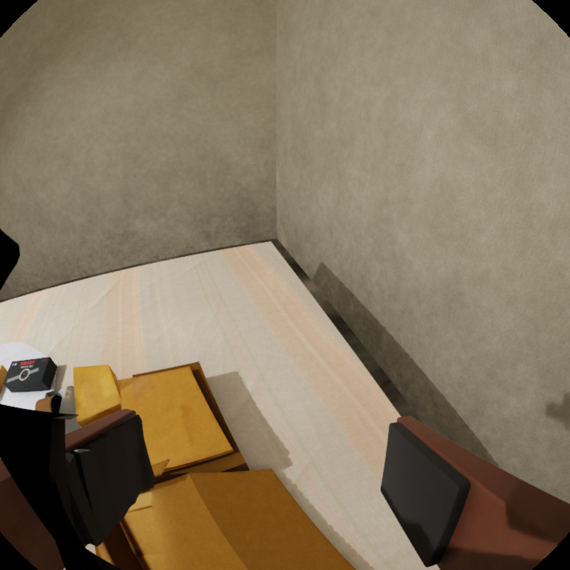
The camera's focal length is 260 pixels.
the spot at pixel [270, 505] or the black smartwatch box @ [22, 369] in front = spot at pixel [270, 505]
depth to the spot at pixel [136, 502] (inches) = 9
the spot at pixel [112, 381]/the spot at pixel [165, 495] closer to camera = spot at pixel [165, 495]
